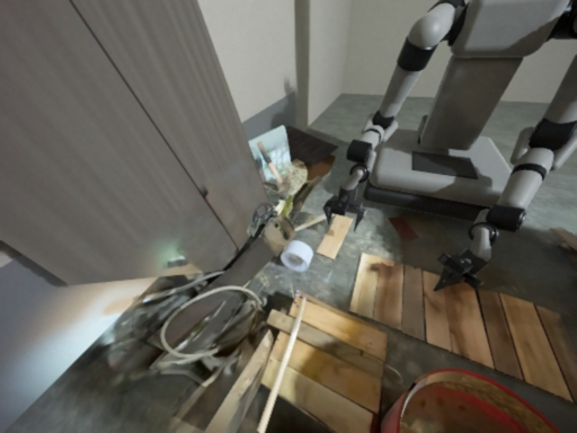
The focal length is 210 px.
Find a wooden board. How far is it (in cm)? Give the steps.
Pixel: (345, 330)
Edges: (340, 340), (350, 319)
Span in the image = √((350 - 340)² + (340 - 319)²) = 23 px
Real span ≈ 5.4 cm
Distance = focal length · real span / span in the image = 210 · 5.4 / 23 = 49.3 cm
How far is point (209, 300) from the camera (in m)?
0.543
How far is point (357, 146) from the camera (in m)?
0.593
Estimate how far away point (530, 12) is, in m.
0.500
